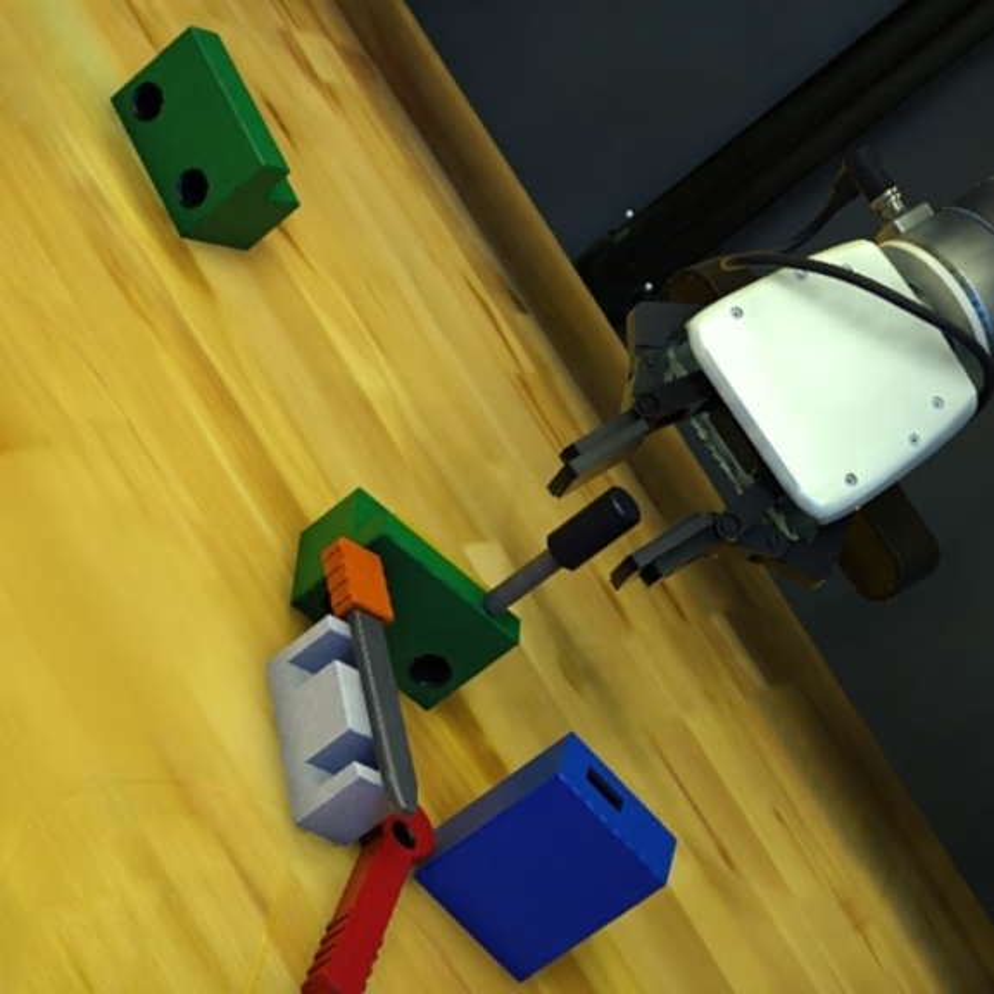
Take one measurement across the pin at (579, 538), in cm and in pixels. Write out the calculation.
Real size: about 7.8 cm
Endpoints: (485, 610), (633, 498)
Apparent size = sqrt((633 - 485)^2 + (610 - 498)^2) = 186 px
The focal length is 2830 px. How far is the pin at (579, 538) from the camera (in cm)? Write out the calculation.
Distance from the camera = focal length * real size / apparent size = 2830 * 7.8 / 186 = 118.7 cm
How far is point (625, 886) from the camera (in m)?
1.073
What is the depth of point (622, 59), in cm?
170.4
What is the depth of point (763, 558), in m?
1.148
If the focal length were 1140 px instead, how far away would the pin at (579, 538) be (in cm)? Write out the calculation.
Distance from the camera = focal length * real size / apparent size = 1140 * 7.8 / 186 = 47.8 cm
